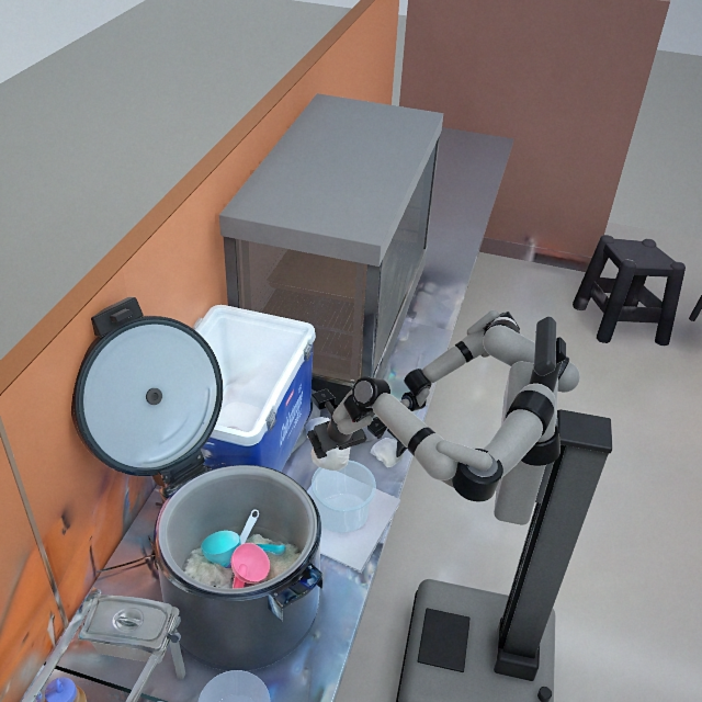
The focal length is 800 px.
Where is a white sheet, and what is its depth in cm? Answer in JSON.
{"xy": [352, 543], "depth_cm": 217.5}
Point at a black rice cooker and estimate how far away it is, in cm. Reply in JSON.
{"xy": [171, 411], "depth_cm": 189.3}
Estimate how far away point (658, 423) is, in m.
3.70
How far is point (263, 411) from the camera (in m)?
2.06
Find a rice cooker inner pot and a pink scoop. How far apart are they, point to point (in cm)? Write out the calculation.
Rice cooker inner pot: at (227, 508), depth ~ 201.2 cm
Pink scoop: at (249, 555), depth ~ 195.8 cm
Gap across the image ~ 12.2 cm
Depth gap = 201.2 - 195.8 = 5.4 cm
Total distance = sqrt(gap across the image**2 + depth gap**2) = sqrt(12.2**2 + 5.4**2) = 13.3 cm
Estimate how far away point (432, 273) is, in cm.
322.0
